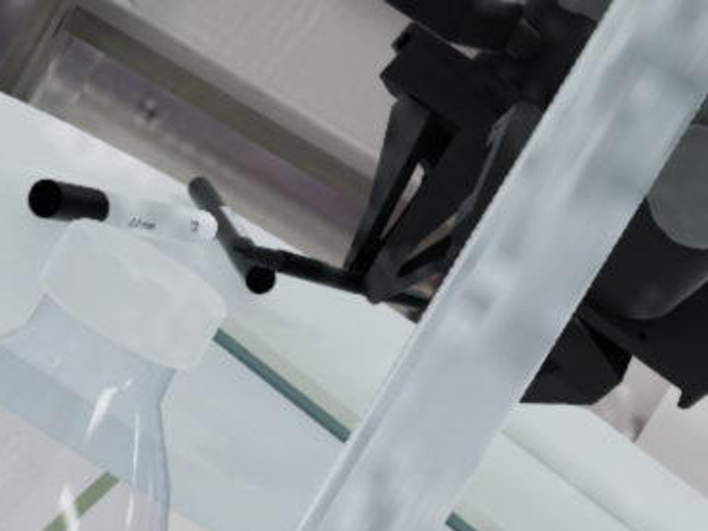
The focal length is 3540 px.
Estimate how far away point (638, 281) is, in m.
1.15
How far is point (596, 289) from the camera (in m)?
1.15
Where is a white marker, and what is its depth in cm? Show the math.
Pixel: (207, 228)
Edges: (155, 238), (162, 202)
Size in the image = √((162 − 155)² + (238 − 202)²) = 37 px
Actual size ≈ 1.5 cm
Distance = focal length × actual size ÷ size in the image = 3540 × 1.5 ÷ 37 = 143.5 cm
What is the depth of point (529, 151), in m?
0.94
